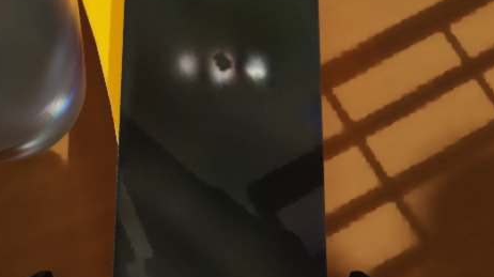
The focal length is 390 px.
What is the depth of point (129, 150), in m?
0.133
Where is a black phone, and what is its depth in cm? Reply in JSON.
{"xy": [253, 62], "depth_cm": 13.8}
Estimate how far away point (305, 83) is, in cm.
13.8
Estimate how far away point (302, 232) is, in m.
0.130
